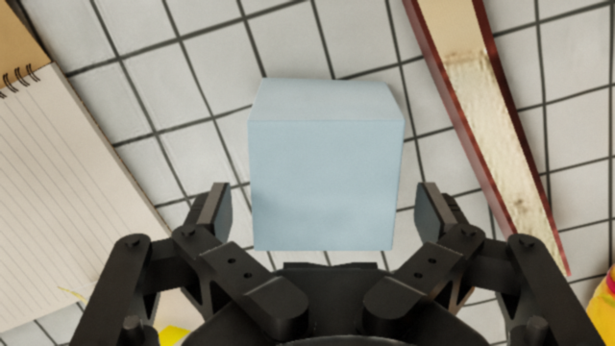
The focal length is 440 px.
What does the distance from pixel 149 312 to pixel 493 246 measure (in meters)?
0.123

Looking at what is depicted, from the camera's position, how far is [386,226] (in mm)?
213

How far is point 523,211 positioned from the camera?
25.8 centimetres

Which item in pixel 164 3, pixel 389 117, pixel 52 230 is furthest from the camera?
pixel 52 230

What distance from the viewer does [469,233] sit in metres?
0.154

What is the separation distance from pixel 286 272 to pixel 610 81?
229 mm

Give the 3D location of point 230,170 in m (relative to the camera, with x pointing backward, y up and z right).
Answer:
(-0.277, 0.002, -0.049)

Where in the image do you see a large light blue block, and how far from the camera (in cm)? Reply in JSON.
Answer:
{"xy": [335, 172], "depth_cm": 19.9}

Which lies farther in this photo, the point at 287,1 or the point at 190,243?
the point at 287,1

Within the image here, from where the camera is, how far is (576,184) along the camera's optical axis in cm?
28.0

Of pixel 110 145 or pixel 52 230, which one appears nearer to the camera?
pixel 110 145

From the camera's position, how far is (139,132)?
26.8 centimetres

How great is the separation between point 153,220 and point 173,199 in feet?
0.063

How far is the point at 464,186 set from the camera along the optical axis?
0.922ft

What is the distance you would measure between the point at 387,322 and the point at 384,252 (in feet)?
0.643

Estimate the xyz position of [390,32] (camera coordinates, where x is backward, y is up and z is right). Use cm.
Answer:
(-24.0, 7.7, 4.6)

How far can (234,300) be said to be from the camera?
125 mm

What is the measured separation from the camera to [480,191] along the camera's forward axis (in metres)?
0.283
